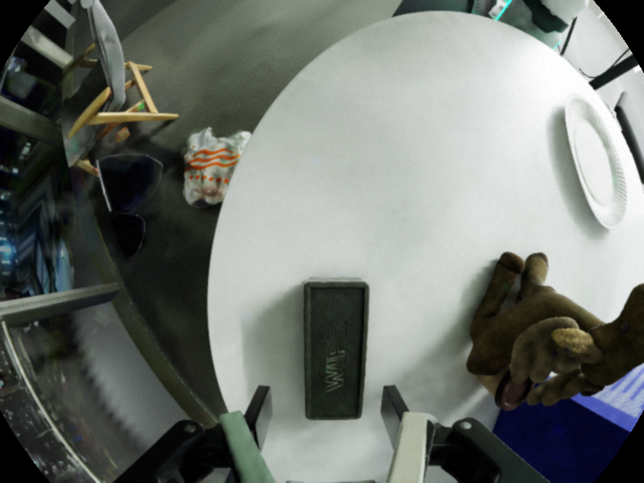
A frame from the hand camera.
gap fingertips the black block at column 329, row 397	6.4 cm
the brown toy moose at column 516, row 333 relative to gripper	right by 14.7 cm, up by 2.1 cm, forward by 1.3 cm
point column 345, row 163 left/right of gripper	right
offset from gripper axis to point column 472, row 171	right by 14.9 cm, up by 16.4 cm
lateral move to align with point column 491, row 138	right by 18.3 cm
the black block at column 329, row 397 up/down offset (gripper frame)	down by 3.7 cm
